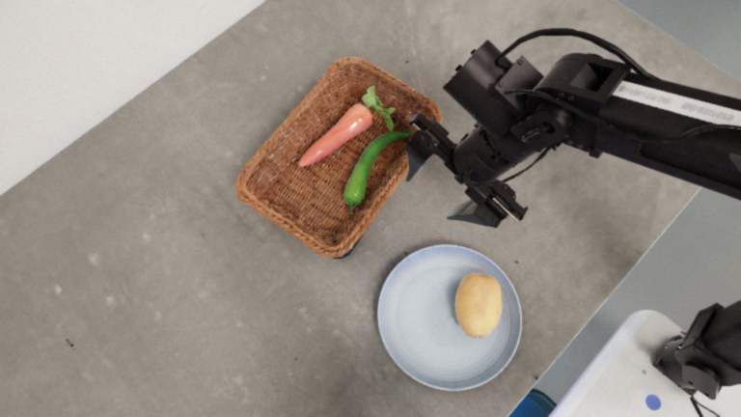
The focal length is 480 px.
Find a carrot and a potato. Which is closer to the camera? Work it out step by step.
Carrot: pixel (357, 113), depth ≈ 73.6 cm
Potato: pixel (475, 297), depth ≈ 63.1 cm
Depths: 63.1 < 73.6
Closer to the camera: potato
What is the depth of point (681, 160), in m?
0.351
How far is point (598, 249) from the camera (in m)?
0.715
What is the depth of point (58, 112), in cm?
73.9
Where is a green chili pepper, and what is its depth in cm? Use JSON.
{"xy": [362, 172], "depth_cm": 70.8}
